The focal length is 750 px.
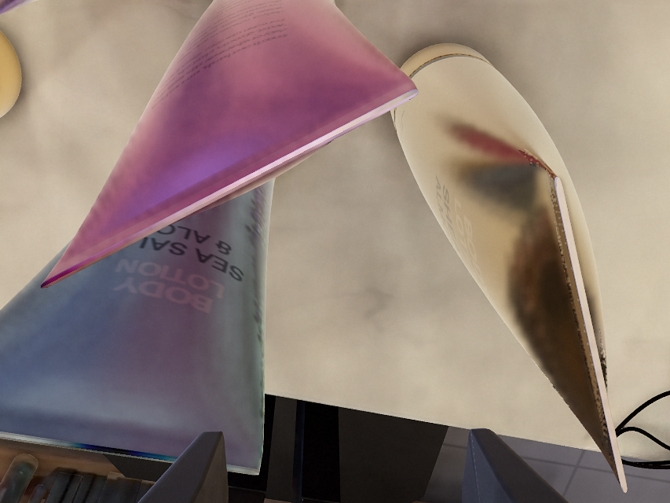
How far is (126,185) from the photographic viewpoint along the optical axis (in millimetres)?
144

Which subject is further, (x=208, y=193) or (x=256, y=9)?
(x=256, y=9)

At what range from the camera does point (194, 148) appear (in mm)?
139

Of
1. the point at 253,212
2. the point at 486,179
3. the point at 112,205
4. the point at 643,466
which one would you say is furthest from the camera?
the point at 643,466

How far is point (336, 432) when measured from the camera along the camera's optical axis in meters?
1.055

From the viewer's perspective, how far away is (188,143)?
0.141 meters

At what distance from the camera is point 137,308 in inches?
7.12

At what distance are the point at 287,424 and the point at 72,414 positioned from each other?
3.887ft

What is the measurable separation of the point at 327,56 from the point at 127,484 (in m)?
1.456

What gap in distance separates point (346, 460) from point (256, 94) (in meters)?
1.274

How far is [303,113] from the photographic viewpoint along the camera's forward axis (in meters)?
0.132

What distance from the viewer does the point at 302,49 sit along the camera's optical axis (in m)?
0.151

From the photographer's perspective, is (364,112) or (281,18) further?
(281,18)

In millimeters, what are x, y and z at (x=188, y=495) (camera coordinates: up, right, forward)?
(-27, -16, 84)

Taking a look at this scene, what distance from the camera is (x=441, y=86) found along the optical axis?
0.240 metres

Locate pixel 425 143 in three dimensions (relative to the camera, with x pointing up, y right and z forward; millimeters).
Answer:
(32, 27, 223)

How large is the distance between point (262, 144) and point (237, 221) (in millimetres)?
101
